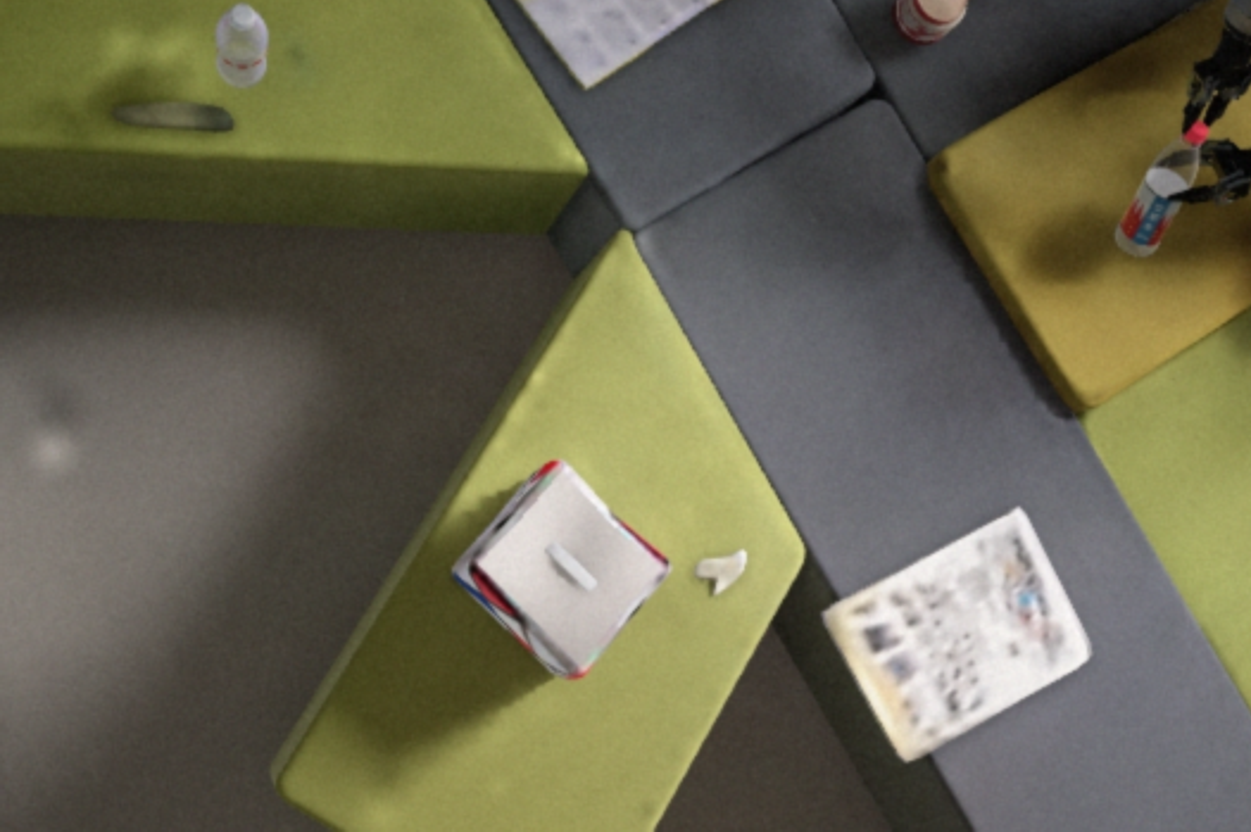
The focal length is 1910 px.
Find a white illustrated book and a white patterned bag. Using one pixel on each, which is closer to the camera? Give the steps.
White illustrated book: pixel (1004, 595), depth: about 277.8 cm
White patterned bag: pixel (564, 607), depth: about 240.5 cm
Compare the depths: 240.5 < 277.8
Answer: white patterned bag
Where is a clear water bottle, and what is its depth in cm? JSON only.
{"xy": [1178, 158], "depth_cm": 267.4}
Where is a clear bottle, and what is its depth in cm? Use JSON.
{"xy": [246, 55], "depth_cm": 245.0}
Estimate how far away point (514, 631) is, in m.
2.488
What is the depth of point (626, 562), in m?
2.436
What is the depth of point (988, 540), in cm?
278.0
